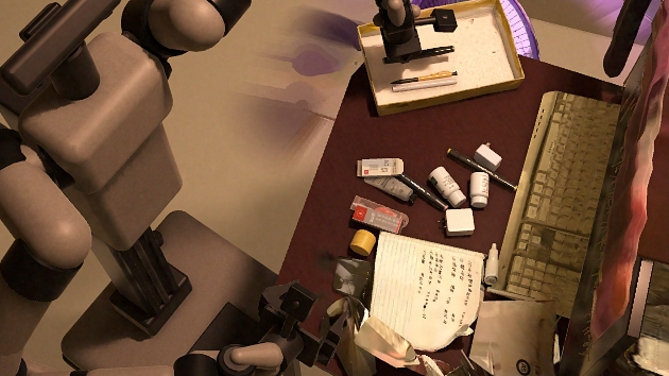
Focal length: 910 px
Tell me the distance from the camera to the hand cream tube at [395, 185]. Answer in meters. Just the number. 1.73
Measure the yellow jar at [365, 245] to the hand cream tube at [395, 185], straight line. Answer in meters. Just the number. 0.14
please estimate depth for the yellow jar at [365, 245]
Answer in meters. Just the number. 1.66
Work out how much farther the white lined notebook at [451, 278] lies from the camera than point [6, 165] does. Answer in meters. Just the number. 0.49
